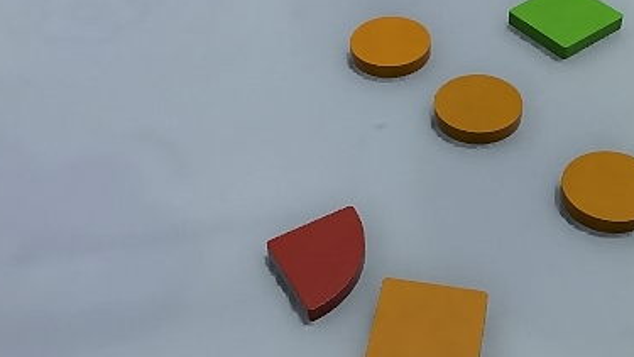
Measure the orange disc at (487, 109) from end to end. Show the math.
True size ≈ 2.6 cm
Endpoints: (432, 109), (522, 109)
Size in the image = 522 - 432 = 90 px
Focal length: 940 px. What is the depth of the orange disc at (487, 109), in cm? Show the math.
Depth = focal length · true size / size in the image = 940 · 2.6 / 90 = 27.2 cm
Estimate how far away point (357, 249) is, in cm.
24.0
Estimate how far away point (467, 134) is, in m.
0.27
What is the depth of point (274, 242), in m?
0.24
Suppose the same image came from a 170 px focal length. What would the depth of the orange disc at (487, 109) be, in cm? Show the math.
Depth = focal length · true size / size in the image = 170 · 2.6 / 90 = 4.9 cm
